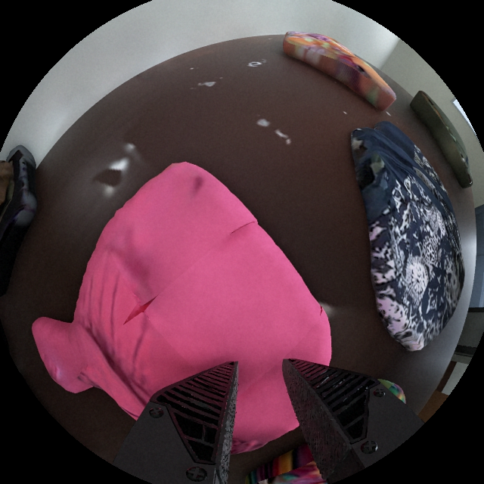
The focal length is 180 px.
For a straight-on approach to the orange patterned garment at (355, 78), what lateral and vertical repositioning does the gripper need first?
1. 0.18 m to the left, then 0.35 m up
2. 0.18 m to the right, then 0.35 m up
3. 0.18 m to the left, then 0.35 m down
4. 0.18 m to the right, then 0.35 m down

2

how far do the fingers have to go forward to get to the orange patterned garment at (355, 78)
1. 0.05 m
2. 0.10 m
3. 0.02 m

1

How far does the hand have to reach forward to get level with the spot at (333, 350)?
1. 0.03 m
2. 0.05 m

1

